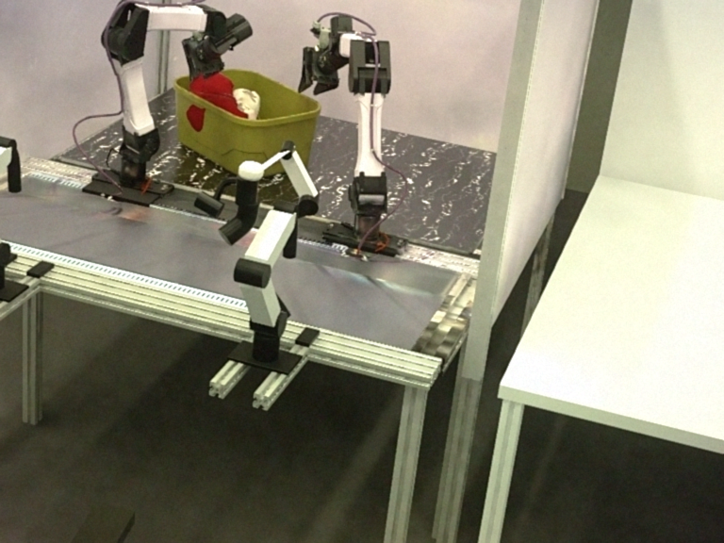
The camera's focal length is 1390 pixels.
the surface at (15, 492) camera depth ... 3.5 meters.
the surface at (205, 305) depth from viewpoint ... 2.9 meters.
Distance (the surface at (459, 423), the surface at (205, 305)) ... 0.6 meters.
the surface at (74, 156) observed depth ... 3.6 meters.
direct distance the surface at (431, 166)–the surface at (15, 492) ... 1.4 meters.
camera-to-surface at (431, 166) distance ... 3.8 meters.
the surface at (28, 498) distance from lens ... 3.5 meters.
